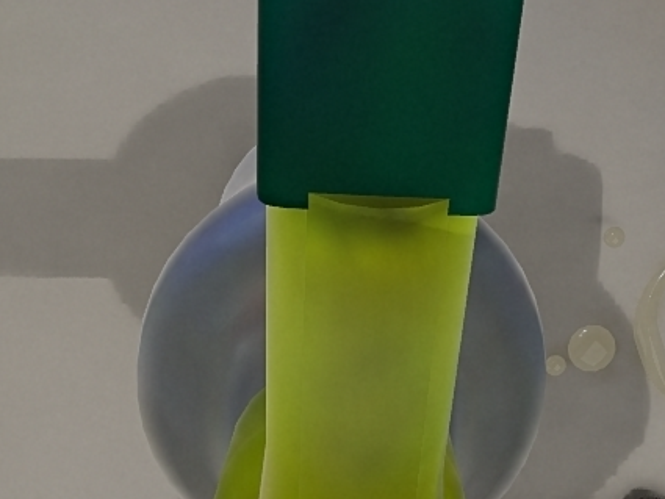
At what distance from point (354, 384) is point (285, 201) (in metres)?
0.012

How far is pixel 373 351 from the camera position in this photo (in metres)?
0.051

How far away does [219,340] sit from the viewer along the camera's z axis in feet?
0.455

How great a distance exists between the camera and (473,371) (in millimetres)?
138

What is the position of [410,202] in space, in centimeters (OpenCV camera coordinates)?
(0.4, -0.3, 4.8)

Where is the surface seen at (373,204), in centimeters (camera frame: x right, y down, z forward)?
(0.2, -0.2, 4.7)

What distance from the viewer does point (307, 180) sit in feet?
0.156

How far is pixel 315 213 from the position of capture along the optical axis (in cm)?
4.8

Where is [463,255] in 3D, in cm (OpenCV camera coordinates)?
(0.8, 0.0, 5.2)

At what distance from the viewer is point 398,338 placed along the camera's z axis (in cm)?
5.1

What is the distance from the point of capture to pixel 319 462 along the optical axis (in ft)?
0.186

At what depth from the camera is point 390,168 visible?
0.047 meters

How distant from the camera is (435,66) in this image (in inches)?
1.75
